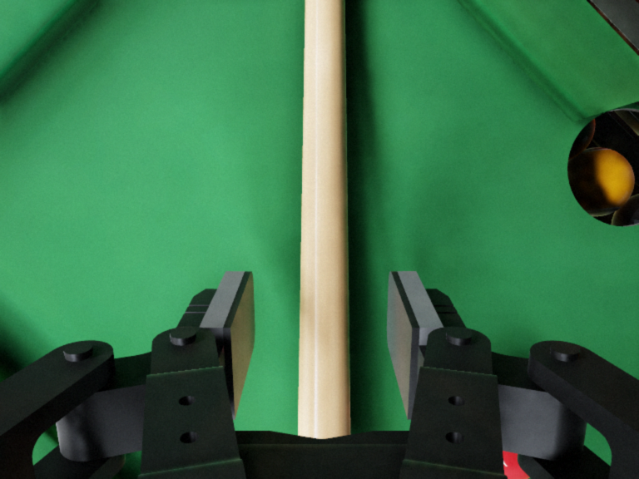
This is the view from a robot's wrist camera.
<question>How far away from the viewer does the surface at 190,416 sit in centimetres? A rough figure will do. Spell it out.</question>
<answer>Eight centimetres.</answer>
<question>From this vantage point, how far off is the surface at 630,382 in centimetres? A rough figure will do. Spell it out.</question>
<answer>Ten centimetres.</answer>
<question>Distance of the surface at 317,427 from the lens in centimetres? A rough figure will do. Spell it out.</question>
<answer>Sixteen centimetres.</answer>
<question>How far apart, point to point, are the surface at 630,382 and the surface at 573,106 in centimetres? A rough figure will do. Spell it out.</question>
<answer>Nine centimetres.</answer>
